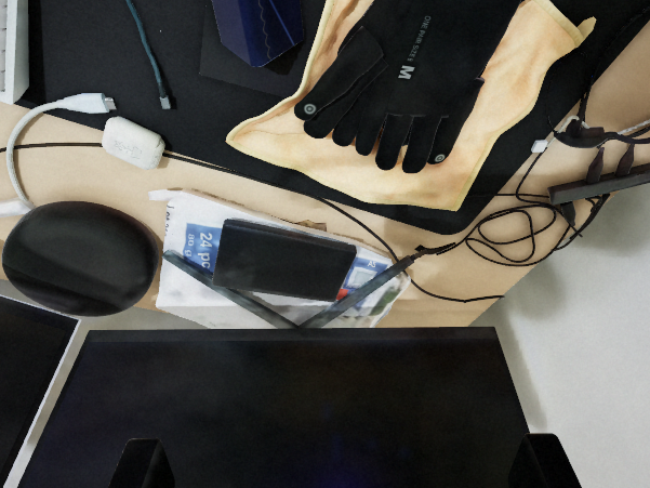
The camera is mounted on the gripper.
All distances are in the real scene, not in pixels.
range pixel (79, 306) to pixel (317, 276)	337 millimeters.
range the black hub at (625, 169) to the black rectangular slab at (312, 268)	383 millimeters.
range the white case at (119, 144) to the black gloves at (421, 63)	312 millimeters.
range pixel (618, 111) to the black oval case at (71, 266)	655 millimeters.
